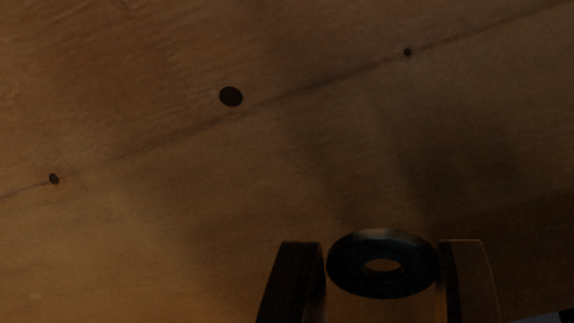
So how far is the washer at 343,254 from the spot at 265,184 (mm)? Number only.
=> 137
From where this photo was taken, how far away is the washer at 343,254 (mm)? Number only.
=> 87
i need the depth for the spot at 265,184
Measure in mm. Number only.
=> 223
